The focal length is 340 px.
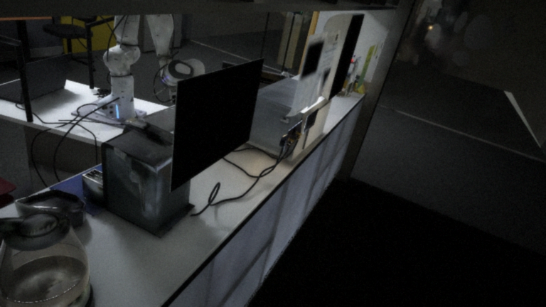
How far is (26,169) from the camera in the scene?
99.06 inches

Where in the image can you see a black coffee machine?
[154, 211]

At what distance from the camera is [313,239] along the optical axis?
247.2cm

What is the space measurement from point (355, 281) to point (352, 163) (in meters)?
1.23

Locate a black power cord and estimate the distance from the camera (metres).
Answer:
(225,200), 1.207 metres

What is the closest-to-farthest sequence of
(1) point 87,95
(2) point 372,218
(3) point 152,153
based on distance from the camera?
(3) point 152,153 → (1) point 87,95 → (2) point 372,218

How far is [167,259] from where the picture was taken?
0.94 metres

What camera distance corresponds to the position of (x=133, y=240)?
38.29 inches

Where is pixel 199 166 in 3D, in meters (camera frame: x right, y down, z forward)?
(-0.159, 0.028, 0.735)

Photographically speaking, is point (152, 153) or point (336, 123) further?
point (336, 123)

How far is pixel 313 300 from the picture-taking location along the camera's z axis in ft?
6.60

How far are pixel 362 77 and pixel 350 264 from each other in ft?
4.23

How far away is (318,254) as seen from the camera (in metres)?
2.35

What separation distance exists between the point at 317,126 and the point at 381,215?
156.6cm

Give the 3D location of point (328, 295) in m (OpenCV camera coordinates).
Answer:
(0.339, 0.866, 2.060)

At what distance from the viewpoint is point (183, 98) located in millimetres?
592

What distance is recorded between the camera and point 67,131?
5.464ft

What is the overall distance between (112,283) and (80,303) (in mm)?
108

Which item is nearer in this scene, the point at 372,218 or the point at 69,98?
the point at 69,98
